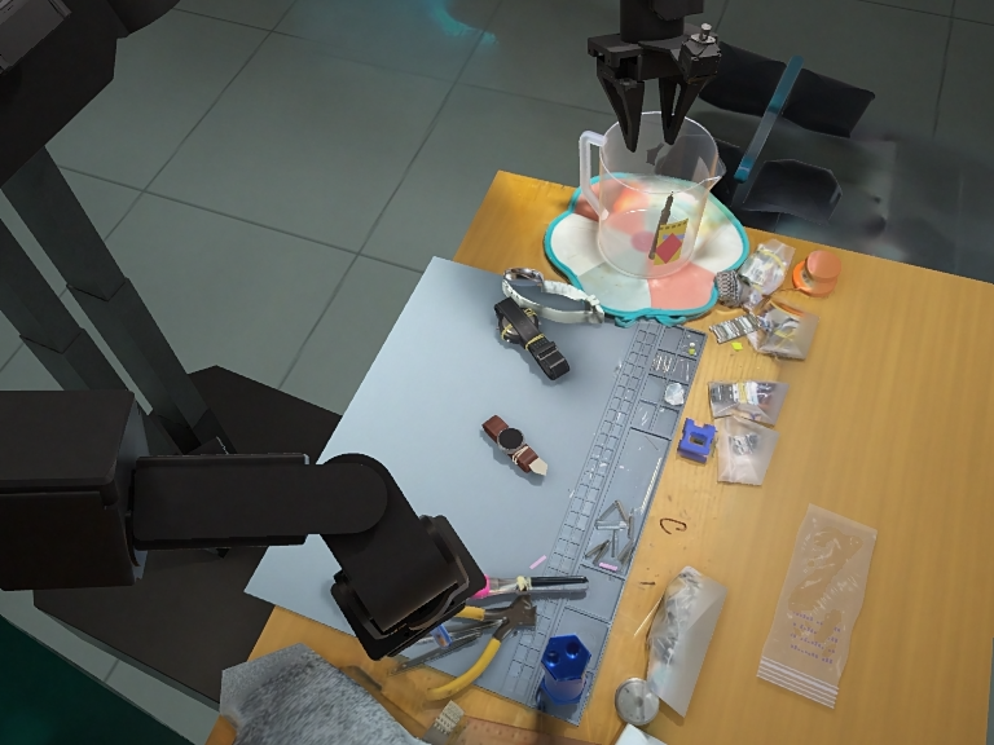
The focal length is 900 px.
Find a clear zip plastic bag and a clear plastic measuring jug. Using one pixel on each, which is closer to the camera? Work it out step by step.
Clear zip plastic bag: at (818, 593), depth ≈ 79.8 cm
Clear plastic measuring jug: at (633, 232), depth ≈ 95.1 cm
Compare the depths: 79.8 < 95.1
Closer: clear zip plastic bag
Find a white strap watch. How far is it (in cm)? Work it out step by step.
Pixel: (511, 274)
Edge pixels: (503, 278), (603, 321)
Size in pixels = sqrt((603 - 503)^2 + (321 - 278)^2) = 109 px
Physical size ≈ 12.1 cm
Distance = focal length * physical size / size in pixels = 900 * 12.1 / 109 = 99.9 cm
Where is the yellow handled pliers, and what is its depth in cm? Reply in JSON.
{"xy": [520, 613], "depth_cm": 80.4}
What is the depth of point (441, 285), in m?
1.027
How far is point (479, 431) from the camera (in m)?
0.918
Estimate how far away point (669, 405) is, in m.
0.925
